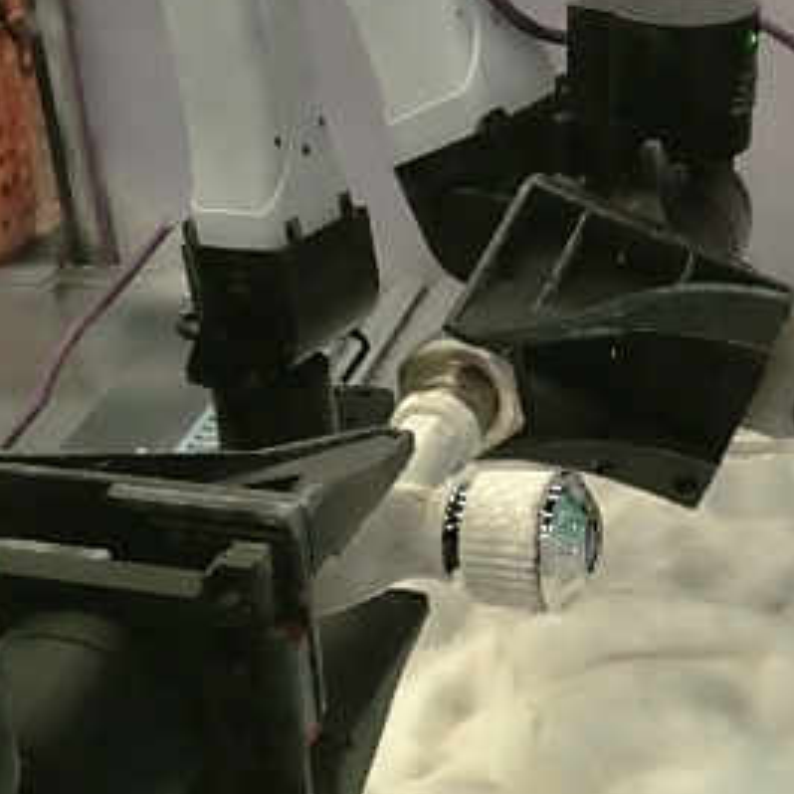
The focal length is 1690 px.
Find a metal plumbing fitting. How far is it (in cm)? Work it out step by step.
Location: (488, 392)
Edge pixels: (420, 343), (524, 422)
Apparent size = √((524 - 420)² + (422 - 343)²) = 131 px
Physical size ≈ 4.1 cm
Distance = focal length × physical size / apparent size = 1690 × 4.1 / 131 = 52.9 cm
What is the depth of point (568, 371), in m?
0.63
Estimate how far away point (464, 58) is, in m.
0.68
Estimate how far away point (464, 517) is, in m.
0.45
